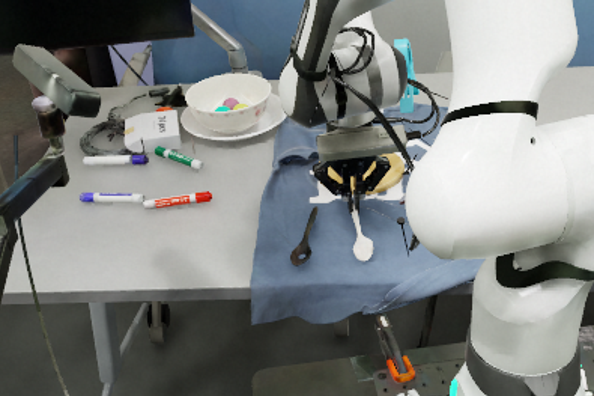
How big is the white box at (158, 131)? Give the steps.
True size ≈ 11.3 cm
Edges: (124, 135), (178, 129)
Apparent size = √((178 − 124)² + (135 − 129)²) = 54 px
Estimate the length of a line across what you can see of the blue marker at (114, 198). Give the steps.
True size ≈ 9.6 cm
Edges: (93, 198), (144, 198)
Apparent size = 144 − 93 = 51 px
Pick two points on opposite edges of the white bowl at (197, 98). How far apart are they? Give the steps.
True size ≈ 17.7 cm
Edges: (186, 103), (268, 103)
Apparent size = 268 − 186 = 82 px
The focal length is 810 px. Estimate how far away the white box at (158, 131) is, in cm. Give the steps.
Depth = focal length × true size / apparent size = 810 × 11.3 / 54 = 169.5 cm
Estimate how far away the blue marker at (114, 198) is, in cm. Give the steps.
Depth = focal length × true size / apparent size = 810 × 9.6 / 51 = 152.5 cm
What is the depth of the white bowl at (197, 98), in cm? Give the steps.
Depth = focal length × true size / apparent size = 810 × 17.7 / 82 = 174.8 cm
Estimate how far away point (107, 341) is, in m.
1.835
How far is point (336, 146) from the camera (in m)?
1.218
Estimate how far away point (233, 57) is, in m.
1.854
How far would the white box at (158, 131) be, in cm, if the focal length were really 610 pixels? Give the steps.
Depth = focal length × true size / apparent size = 610 × 11.3 / 54 = 127.6 cm
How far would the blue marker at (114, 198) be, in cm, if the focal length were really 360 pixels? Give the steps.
Depth = focal length × true size / apparent size = 360 × 9.6 / 51 = 67.8 cm
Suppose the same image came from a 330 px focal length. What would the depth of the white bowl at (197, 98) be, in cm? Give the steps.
Depth = focal length × true size / apparent size = 330 × 17.7 / 82 = 71.2 cm
